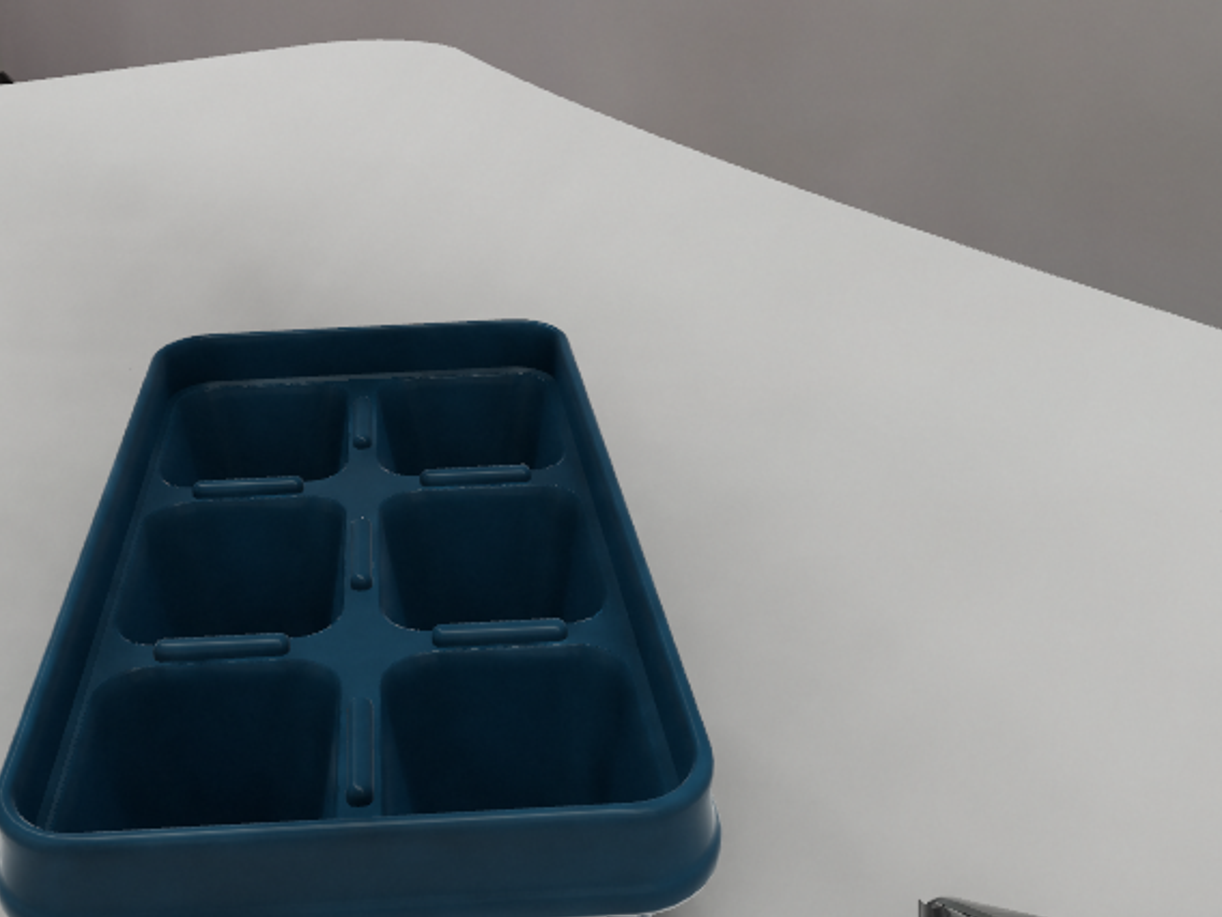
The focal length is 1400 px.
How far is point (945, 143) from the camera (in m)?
0.747
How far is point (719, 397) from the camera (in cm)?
26.6
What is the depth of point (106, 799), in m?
0.143
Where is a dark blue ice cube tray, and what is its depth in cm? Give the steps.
Position in the image: (340, 668)
Opposite edges: (25, 703), (683, 666)
Size in the image = sqrt((683 - 25)^2 + (703 - 666)^2) = 659 px
Physical size: about 6.3 cm
Depth = focal length * physical size / size in the image = 1400 * 6.3 / 659 = 13.4 cm
